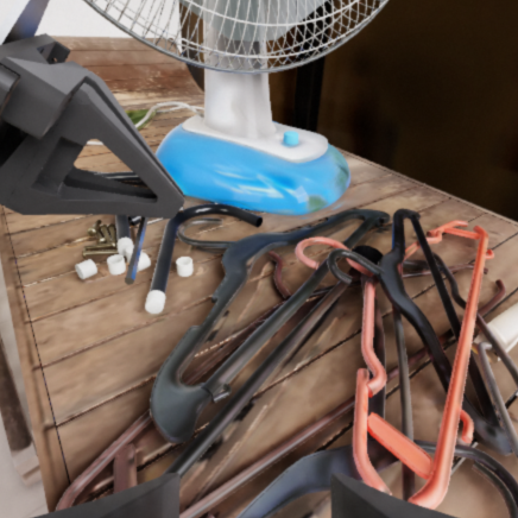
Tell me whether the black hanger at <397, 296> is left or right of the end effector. right
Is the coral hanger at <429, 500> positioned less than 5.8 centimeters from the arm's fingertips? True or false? false
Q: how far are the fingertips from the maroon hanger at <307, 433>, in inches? ~5.1 inches
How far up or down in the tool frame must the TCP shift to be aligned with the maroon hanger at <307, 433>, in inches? down: 1.5 inches
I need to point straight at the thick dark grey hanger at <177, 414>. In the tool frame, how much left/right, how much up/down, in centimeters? left: 4.7 centimeters / down: 2.2 centimeters
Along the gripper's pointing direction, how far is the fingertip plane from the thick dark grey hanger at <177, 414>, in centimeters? ~11.1 centimeters
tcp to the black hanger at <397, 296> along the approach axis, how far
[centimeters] ~18.8 centimeters
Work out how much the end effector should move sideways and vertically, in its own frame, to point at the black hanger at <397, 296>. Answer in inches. right: 4.1 inches / up: 1.4 inches
